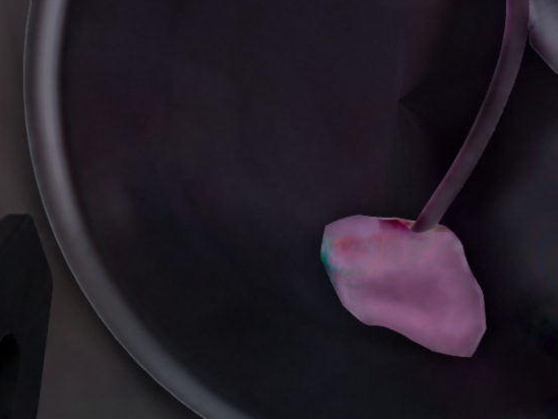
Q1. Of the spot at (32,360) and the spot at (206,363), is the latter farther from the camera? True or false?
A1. true

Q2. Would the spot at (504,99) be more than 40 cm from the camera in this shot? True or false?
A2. false

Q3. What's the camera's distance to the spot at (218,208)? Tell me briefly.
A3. The spot at (218,208) is at a depth of 20.7 cm.

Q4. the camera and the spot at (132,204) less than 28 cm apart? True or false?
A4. true

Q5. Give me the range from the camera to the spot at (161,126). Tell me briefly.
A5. The estimated depth of the spot at (161,126) from the camera is 20.4 cm.

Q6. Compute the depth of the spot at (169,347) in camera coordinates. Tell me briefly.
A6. The spot at (169,347) has a depth from the camera of 18.8 cm.

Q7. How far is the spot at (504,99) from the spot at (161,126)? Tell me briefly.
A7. The estimated distance from the spot at (161,126) to the spot at (504,99) is 8.0 cm.

